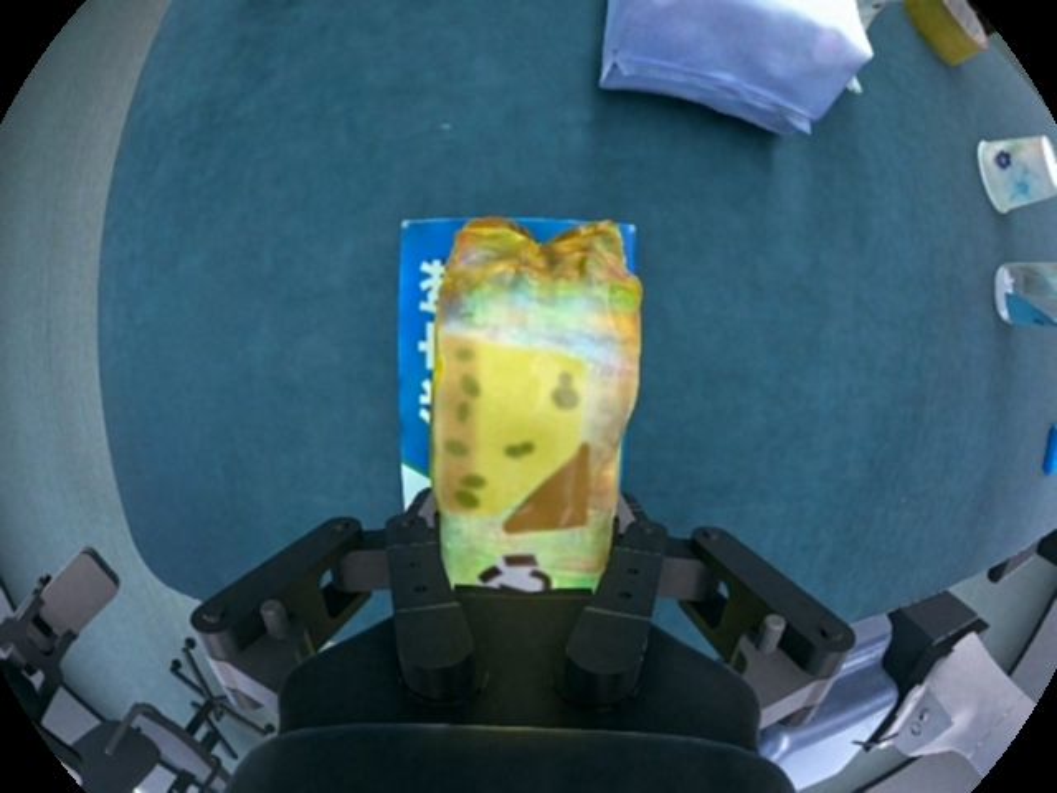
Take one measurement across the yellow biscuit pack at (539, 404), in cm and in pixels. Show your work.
Actual size ~ 5.6 cm
Edges: (431, 399), (632, 409)
Apparent size = sqrt((632 - 431)**2 + (409 - 399)**2) = 201 px
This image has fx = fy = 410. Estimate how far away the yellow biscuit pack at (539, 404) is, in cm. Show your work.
Depth = focal length * actual size / apparent size = 410 * 5.6 / 201 = 11.4 cm
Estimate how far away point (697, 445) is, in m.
0.217
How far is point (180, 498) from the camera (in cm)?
22.9
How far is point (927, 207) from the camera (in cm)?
18.3
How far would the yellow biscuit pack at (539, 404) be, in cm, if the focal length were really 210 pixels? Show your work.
Depth = focal length * actual size / apparent size = 210 * 5.6 / 201 = 5.9 cm
